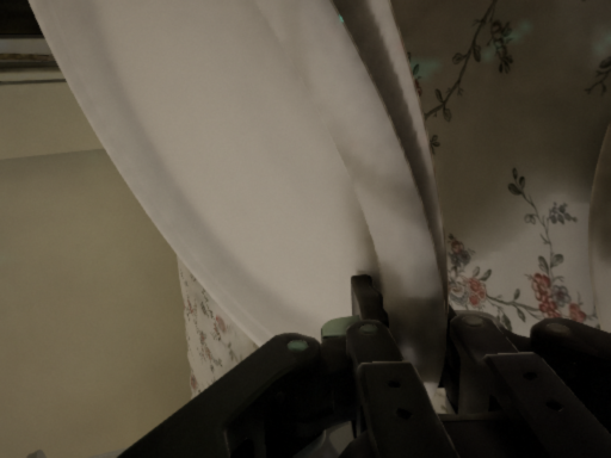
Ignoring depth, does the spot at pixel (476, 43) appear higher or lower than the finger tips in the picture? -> higher
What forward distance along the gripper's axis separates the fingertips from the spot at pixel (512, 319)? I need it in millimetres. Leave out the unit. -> 78
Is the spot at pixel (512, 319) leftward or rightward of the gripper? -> right
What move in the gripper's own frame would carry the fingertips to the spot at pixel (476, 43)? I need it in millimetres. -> 57 to the right / 91 up / 92 forward
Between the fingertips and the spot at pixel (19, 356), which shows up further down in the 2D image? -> the spot at pixel (19, 356)
